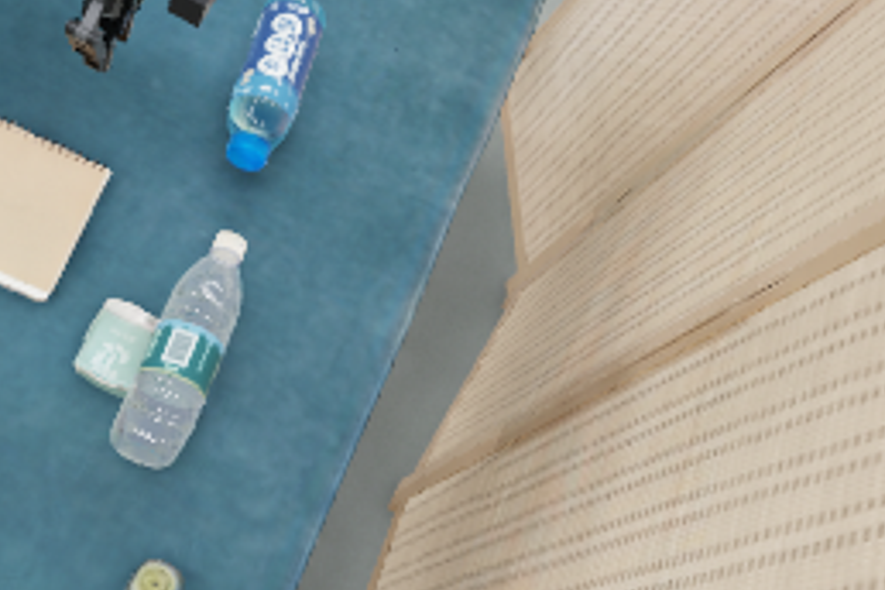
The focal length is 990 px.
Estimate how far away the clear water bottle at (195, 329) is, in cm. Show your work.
True size ~ 21.4 cm
Opposite edges: (136, 462), (231, 250)
Size in the image = sqrt((231 - 136)**2 + (462 - 250)**2) = 232 px
Depth = focal length * true size / size in the image = 990 * 21.4 / 232 = 91.3 cm
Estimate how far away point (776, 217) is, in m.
1.015
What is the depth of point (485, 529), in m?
1.257
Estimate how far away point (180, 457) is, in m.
0.879
